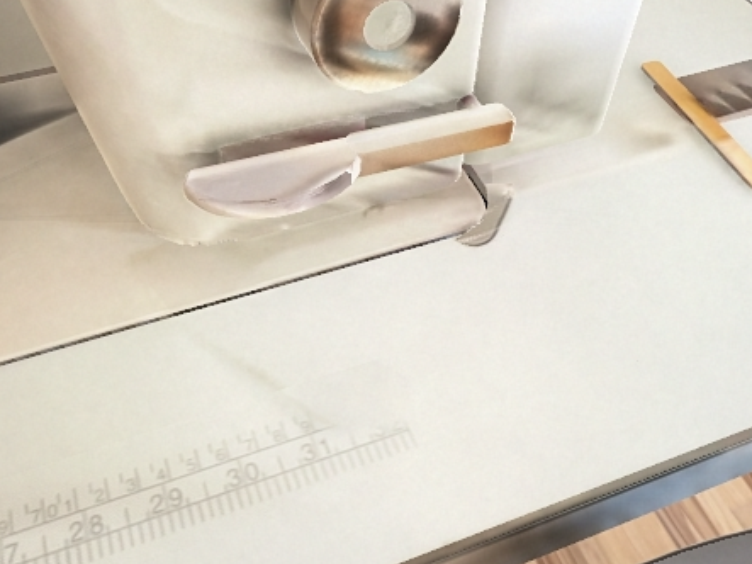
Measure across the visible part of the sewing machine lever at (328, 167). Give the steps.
True size ~ 12.7 cm
Opposite edges: (193, 204), (513, 118)
Apparent size = sqrt((513 - 193)**2 + (204 - 118)**2) = 331 px
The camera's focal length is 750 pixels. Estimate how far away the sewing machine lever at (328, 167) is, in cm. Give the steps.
Distance from the camera = focal length * true size / apparent size = 750 * 12.7 / 331 = 28.8 cm
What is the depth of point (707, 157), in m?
0.353
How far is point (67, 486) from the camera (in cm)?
24.7
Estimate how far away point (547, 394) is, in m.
0.271
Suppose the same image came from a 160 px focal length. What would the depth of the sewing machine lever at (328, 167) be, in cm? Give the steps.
Distance from the camera = focal length * true size / apparent size = 160 * 12.7 / 331 = 6.1 cm
